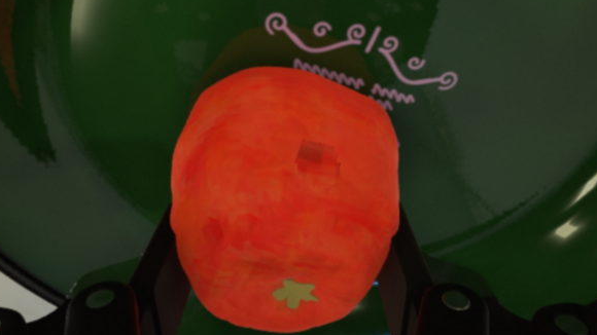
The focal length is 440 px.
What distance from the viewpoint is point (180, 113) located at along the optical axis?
0.428ft

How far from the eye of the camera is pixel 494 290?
169mm

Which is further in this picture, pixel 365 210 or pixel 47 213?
pixel 47 213

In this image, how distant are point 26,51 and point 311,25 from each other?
0.073m

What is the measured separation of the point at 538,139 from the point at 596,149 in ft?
0.064

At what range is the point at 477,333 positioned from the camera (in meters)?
0.075

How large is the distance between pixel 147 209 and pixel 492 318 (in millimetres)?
117

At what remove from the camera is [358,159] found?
105mm

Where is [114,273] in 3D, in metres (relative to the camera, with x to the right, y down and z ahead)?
(-0.041, 0.024, 0.098)

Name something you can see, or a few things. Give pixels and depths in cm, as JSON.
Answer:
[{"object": "orange fruit", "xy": [244, 229], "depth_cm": 9.2}]

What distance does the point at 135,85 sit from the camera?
12.4 centimetres

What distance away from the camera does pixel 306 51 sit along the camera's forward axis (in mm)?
117

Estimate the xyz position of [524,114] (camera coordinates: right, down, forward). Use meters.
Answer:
(0.067, -0.016, 0.131)

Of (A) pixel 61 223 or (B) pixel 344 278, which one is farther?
(A) pixel 61 223

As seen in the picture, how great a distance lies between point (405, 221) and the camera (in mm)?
111

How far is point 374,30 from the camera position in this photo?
0.113 m

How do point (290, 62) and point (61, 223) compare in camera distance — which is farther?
point (61, 223)

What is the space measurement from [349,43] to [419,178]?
5.6 centimetres
